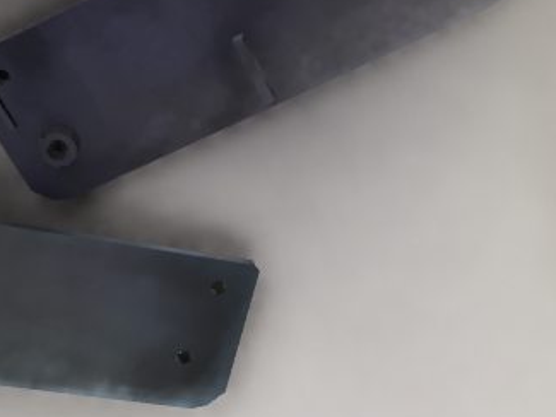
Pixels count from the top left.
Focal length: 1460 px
Tell me if pixel [447, 354] is beyond 40 cm from the camera. Answer in JSON. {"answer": false}
is the camera less than 40 cm away from pixel [372, 103]
Answer in JSON. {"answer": true}
Could you estimate how far pixel [209, 2] is from the camera in cm? Answer in JSON. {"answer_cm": 22.3}
Please give distance of pixel [235, 223] from pixel [447, 354]. Report lengths in cm. Answer in JSON. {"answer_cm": 4.5}
Where along the depth axis is pixel [368, 156], counting from the camera in cm? Answer in JSON. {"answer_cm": 23.9}
